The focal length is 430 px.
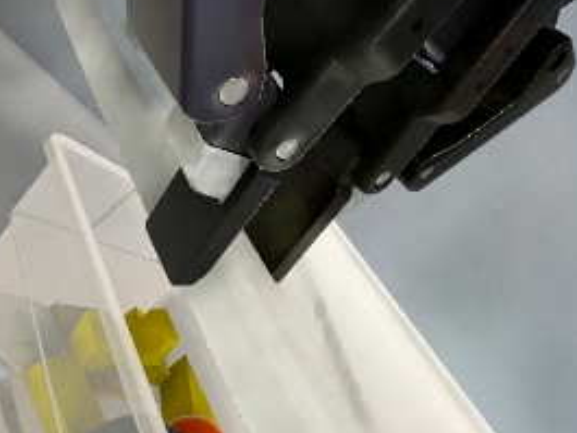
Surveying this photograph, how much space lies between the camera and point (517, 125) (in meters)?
0.84

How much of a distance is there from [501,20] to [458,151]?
43mm

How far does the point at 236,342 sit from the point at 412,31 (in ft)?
0.23

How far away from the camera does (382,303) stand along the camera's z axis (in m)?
0.26

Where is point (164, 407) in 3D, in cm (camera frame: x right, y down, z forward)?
(-9.1, 14.1, 32.9)

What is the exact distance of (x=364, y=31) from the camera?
0.222 ft

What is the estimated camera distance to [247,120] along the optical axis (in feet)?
0.26

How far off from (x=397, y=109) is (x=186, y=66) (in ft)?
0.19

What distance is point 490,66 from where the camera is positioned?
0.291 feet

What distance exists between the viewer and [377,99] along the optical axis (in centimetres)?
10.3

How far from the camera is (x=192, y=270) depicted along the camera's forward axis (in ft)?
0.33

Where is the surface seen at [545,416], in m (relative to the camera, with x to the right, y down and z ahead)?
(0.730, 0.559, 1.231)

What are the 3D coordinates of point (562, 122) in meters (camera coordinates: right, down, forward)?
(0.561, -0.194, 0.860)

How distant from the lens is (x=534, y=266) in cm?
99.9

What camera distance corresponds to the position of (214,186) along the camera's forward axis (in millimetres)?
87
